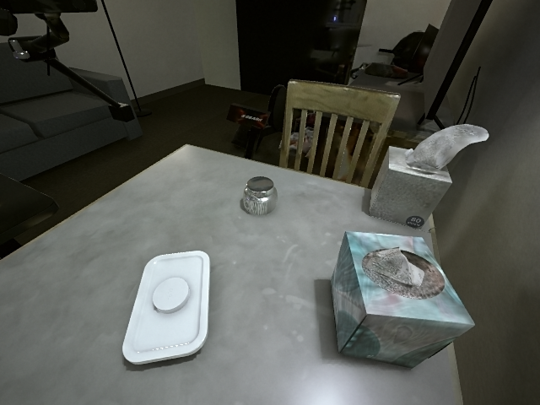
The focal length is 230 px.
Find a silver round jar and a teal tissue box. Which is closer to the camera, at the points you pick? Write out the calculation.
Silver round jar: at (263, 202), depth ~ 49.4 cm
Teal tissue box: at (373, 311), depth ~ 23.1 cm
Comparison: 23.1 < 49.4
Closer to the camera: teal tissue box
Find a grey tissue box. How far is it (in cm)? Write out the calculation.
Position in the image: (399, 195)
Edge pixels: (390, 146), (448, 188)
Apparent size = sqrt((448 - 390)**2 + (188 - 146)**2) = 72 px
Physical size ~ 15.0 cm
Distance from the camera = focal length * physical size / apparent size = 230 * 15.0 / 72 = 47.9 cm
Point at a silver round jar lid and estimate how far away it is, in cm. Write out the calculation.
Position in the image: (261, 186)
Edge pixels: (246, 186), (273, 186)
Apparent size = 273 - 246 = 27 px
Physical size ~ 5.9 cm
Distance from the camera = focal length * physical size / apparent size = 230 * 5.9 / 27 = 50.3 cm
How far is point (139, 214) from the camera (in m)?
0.514
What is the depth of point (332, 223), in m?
0.507
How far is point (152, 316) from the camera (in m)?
0.318
